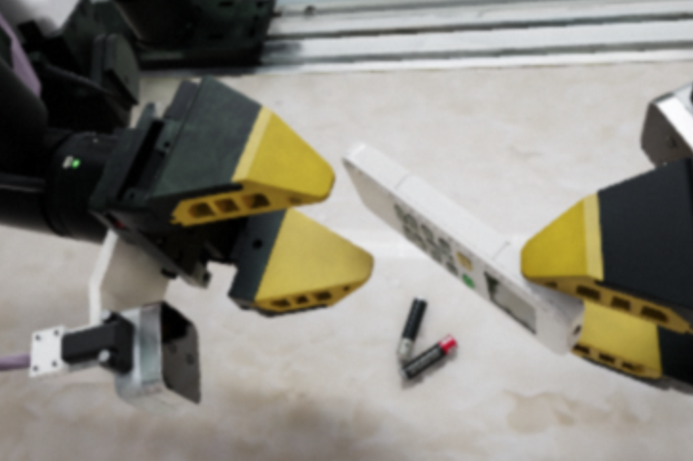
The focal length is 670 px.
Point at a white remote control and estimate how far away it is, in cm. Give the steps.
Location: (483, 268)
Edges: (348, 154), (581, 335)
Apparent span = sqrt((581 - 348)**2 + (335 - 154)**2) = 295 px
True span ~ 12.9 cm
Distance = focal length * true span / apparent span = 670 * 12.9 / 295 = 29.3 cm
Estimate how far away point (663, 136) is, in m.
0.309
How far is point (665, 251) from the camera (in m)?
0.231
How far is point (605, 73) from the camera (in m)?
0.521
